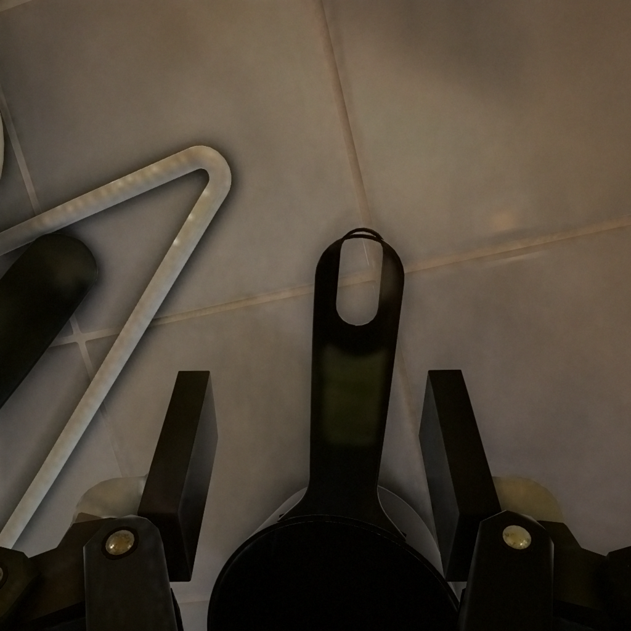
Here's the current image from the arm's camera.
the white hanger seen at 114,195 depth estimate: 20.1 centimeters
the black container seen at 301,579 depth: 22.7 centimeters
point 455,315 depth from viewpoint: 19.6 centimeters
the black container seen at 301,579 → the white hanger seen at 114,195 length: 15.2 centimeters
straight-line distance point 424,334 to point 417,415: 2.8 centimeters
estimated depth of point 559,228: 18.4 centimeters
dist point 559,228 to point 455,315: 4.0 centimeters
